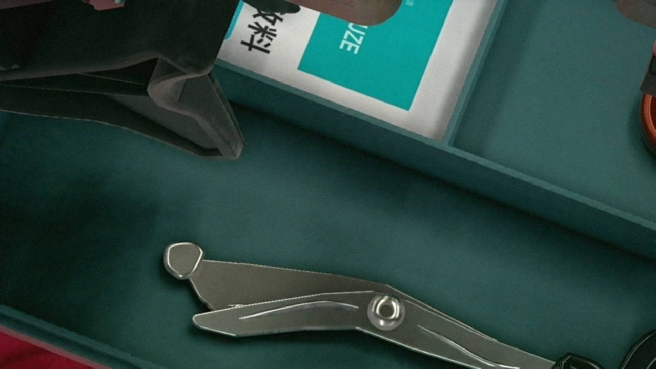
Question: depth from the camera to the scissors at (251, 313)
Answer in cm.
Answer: 57.5

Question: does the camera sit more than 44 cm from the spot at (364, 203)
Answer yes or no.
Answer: yes

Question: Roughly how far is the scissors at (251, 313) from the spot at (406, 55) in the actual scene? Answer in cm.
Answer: 7.4

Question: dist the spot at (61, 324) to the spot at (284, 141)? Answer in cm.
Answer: 6.9

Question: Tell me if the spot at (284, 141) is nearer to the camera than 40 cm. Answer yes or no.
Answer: no

